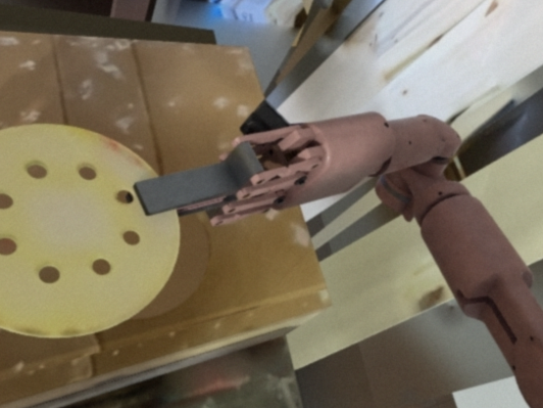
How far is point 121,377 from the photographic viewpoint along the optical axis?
471 mm

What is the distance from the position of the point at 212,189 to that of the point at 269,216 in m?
0.22

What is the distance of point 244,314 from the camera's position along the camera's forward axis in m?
0.48

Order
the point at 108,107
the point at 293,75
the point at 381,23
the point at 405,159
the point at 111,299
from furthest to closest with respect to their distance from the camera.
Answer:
1. the point at 293,75
2. the point at 381,23
3. the point at 108,107
4. the point at 405,159
5. the point at 111,299

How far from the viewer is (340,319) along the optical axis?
4.278ft

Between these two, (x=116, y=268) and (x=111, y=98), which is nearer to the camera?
(x=116, y=268)

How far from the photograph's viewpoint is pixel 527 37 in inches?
34.13

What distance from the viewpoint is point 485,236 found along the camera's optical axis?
0.42 meters

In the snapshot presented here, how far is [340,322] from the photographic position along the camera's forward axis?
1.30 m

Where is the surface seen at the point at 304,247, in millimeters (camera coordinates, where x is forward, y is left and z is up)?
(537, -36, -45)

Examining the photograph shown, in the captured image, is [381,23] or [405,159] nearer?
[405,159]

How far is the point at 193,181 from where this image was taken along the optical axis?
0.32 m

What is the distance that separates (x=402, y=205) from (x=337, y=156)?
221 millimetres

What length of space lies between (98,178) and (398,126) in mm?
268

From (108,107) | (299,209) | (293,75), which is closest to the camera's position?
(108,107)

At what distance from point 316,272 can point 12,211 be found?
32.5 centimetres

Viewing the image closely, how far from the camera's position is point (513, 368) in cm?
39.6

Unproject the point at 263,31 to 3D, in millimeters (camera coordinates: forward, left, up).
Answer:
(1269, 18, 439)

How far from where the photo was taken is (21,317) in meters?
0.24

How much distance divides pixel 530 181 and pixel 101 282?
807 mm

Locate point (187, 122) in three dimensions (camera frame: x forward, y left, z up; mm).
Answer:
(549, 88, 88)
